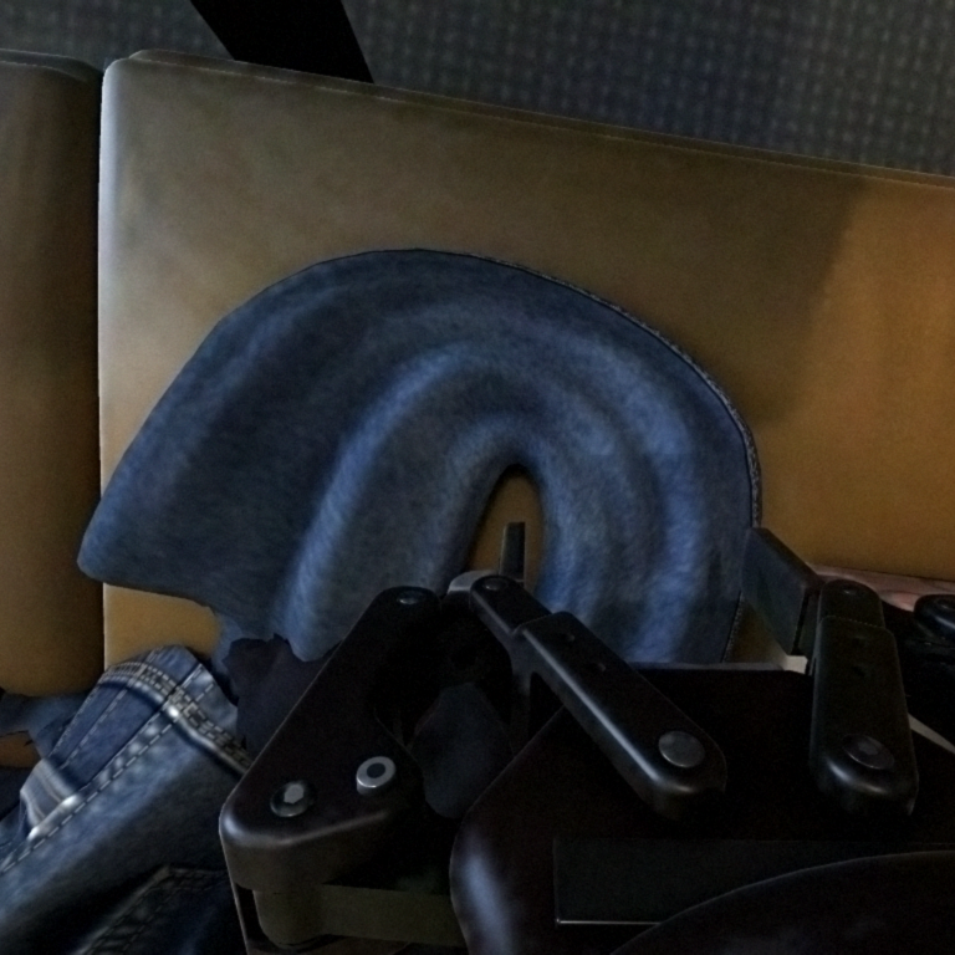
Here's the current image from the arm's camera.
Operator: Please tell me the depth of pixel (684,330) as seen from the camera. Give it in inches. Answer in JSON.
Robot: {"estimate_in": 9.4}
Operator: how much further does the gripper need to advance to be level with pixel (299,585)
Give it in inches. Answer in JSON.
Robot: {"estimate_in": 0.7}
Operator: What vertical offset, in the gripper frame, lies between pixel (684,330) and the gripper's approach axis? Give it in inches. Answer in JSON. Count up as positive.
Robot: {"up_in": 2.6}
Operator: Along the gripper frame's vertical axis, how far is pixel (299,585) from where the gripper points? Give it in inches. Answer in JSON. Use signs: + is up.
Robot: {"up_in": -1.0}
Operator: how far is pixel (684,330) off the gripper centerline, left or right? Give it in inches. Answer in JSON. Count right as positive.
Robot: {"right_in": 1.5}
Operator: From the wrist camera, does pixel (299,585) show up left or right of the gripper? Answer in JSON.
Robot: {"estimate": "left"}
